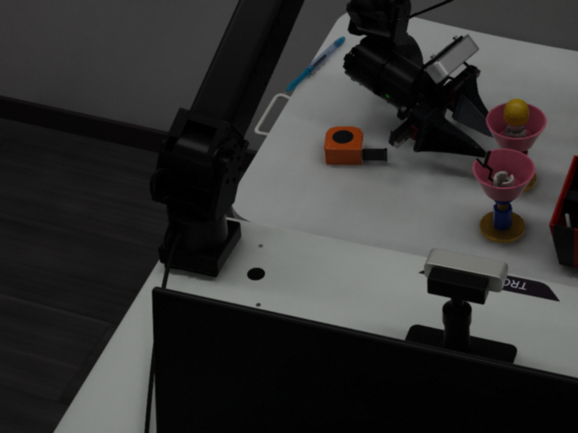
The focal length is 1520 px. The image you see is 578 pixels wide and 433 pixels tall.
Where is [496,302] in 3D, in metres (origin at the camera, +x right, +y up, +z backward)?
(0.211, -0.088, -1.551)

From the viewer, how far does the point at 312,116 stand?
194.3cm

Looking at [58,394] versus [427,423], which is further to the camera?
[58,394]

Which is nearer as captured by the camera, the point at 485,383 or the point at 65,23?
the point at 485,383

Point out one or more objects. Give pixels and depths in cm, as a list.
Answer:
- blue pen (312, 65): 200.6 cm
- yellow light bulb (520, 117): 174.2 cm
- tape measure (347, 142): 185.7 cm
- cracked pink lamp shade (515, 166): 172.5 cm

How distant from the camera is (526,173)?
1.71 meters

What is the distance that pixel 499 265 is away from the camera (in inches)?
56.50

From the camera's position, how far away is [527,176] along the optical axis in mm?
1707

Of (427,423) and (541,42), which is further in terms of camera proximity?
(541,42)

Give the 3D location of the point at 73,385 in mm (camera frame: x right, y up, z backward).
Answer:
(-356, -281, -2522)

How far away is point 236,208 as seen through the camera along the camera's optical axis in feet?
5.97

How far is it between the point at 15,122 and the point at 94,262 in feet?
1.53

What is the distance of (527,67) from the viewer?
1.99 metres

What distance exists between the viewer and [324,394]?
3.968ft

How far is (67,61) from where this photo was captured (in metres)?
2.91

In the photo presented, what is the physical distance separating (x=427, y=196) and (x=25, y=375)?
0.99 m

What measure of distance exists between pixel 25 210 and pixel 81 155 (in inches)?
7.02

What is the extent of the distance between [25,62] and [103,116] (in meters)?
0.18
